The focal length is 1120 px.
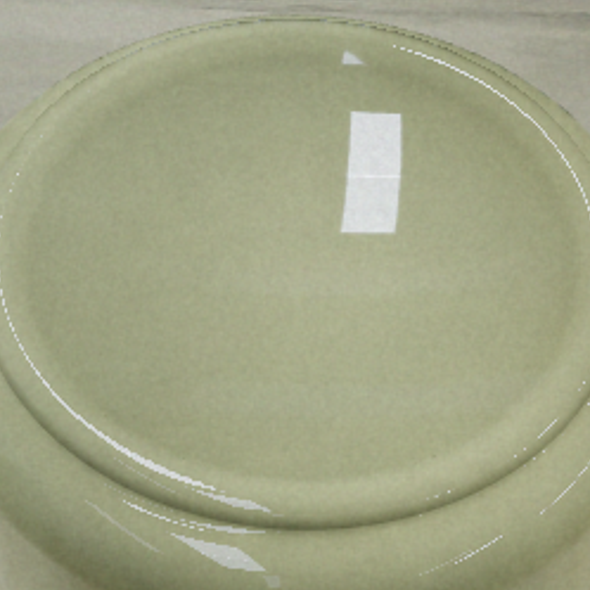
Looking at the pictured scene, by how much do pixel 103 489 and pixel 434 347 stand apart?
0.036m

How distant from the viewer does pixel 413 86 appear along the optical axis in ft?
0.459

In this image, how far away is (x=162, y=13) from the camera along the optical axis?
0.280 metres

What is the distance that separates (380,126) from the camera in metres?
0.135

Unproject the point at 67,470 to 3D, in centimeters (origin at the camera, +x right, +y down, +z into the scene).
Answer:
(-2.1, 1.6, 10.6)

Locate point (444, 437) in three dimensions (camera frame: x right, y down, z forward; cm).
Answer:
(1.4, 1.4, 11.0)

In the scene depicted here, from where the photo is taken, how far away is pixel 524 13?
28.3 centimetres

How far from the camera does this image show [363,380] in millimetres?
113

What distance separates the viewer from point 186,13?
0.280m

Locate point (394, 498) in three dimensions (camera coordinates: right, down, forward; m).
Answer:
(0.009, 0.018, 0.103)

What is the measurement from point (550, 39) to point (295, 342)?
0.614 feet

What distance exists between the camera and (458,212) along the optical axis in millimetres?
127

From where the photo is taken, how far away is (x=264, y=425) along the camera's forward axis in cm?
11.0

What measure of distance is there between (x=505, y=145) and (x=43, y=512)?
0.068 m

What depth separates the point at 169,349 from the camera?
0.377ft
